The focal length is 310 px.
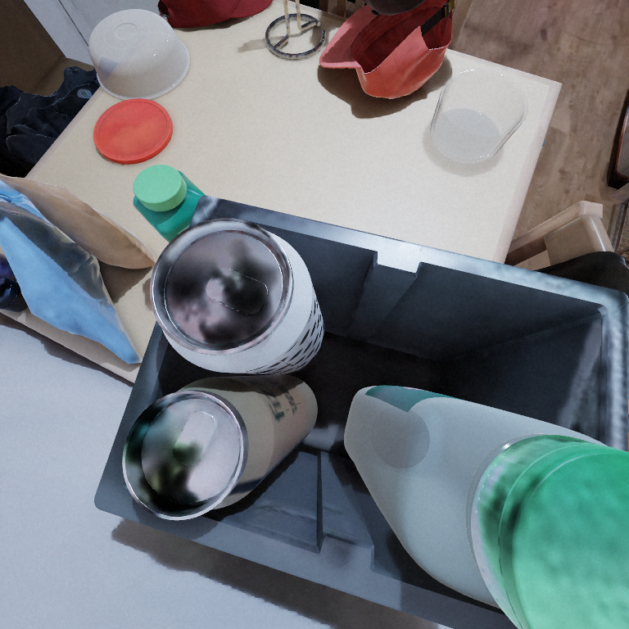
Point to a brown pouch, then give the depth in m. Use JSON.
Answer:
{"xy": [79, 228], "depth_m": 0.432}

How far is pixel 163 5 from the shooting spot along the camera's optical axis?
705mm

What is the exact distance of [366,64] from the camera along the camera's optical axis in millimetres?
652

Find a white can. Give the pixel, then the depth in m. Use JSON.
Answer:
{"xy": [206, 296], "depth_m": 0.120}

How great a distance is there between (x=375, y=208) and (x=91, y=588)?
0.579m

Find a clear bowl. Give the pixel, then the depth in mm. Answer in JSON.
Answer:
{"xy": [472, 127], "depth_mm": 608}

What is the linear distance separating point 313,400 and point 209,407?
116mm

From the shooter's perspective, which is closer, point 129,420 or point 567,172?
point 129,420

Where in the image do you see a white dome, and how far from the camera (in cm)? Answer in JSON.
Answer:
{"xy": [122, 56], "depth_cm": 59.9}

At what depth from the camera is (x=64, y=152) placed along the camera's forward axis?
615 millimetres

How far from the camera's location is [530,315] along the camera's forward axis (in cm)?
18.0

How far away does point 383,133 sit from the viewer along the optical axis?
615mm

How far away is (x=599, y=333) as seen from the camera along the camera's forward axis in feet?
0.495

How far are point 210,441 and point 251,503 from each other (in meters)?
0.057

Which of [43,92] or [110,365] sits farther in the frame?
[43,92]

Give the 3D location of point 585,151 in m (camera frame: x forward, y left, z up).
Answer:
(1.525, -1.347, 0.809)

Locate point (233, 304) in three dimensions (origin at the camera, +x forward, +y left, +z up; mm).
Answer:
(117, 31, 4)

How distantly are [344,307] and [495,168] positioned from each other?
1.769ft

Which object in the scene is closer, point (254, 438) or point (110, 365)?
point (254, 438)

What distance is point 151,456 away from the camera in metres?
0.116

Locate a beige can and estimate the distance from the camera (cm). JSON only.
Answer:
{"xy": [180, 456], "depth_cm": 11.5}

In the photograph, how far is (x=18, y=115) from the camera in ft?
2.864
